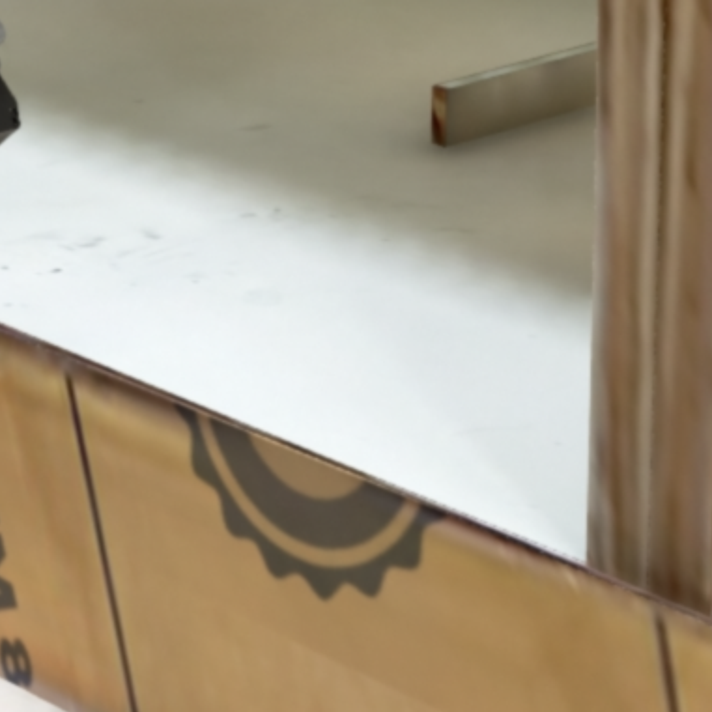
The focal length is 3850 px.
pixel (x=570, y=432) depth value ... 1023 mm
the wood offcut @ (x=516, y=83) depth (from camera) ... 1296 mm
the wood offcut @ (x=516, y=83) distance from pixel (x=163, y=664) ... 307 mm
est. distance pixel (x=96, y=150) to pixel (x=331, y=223) ... 110 mm
deeper of pixel (x=163, y=664) and pixel (x=96, y=150) ... pixel (x=96, y=150)
farther from lens, pixel (x=322, y=475) or pixel (x=331, y=223) ... pixel (x=331, y=223)
